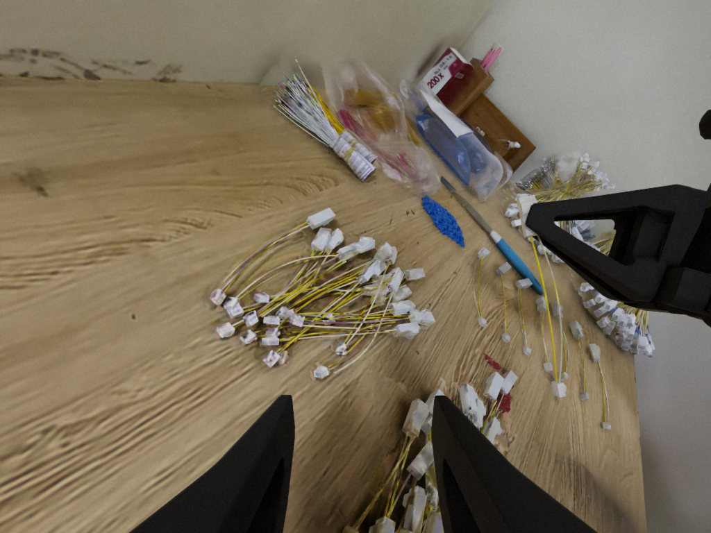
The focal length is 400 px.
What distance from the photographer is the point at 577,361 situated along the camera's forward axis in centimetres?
50.3

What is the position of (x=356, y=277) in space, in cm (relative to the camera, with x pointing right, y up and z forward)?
(0.1, -0.9, 33.3)

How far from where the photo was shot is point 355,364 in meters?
0.293

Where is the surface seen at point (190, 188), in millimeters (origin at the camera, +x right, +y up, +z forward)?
(-126, 60, 305)

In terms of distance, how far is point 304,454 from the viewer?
0.230 metres

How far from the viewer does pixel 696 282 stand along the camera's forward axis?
0.201 m

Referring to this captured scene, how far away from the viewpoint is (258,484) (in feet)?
0.241

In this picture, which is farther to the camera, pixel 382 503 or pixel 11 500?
pixel 382 503

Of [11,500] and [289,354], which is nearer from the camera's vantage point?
[11,500]

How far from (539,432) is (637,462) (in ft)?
0.547

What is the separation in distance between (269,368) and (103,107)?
238mm

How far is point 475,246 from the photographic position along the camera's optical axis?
1.763 ft

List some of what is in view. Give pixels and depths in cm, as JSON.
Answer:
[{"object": "red box", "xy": [448, 62], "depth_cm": 72.4}, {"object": "wire bundles", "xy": [578, 183], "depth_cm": 69.6}]

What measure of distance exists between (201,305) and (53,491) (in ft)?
0.372

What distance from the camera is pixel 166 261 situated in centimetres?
25.5

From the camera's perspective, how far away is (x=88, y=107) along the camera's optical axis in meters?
0.296

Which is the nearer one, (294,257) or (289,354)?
(289,354)

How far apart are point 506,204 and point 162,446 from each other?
68.0 centimetres
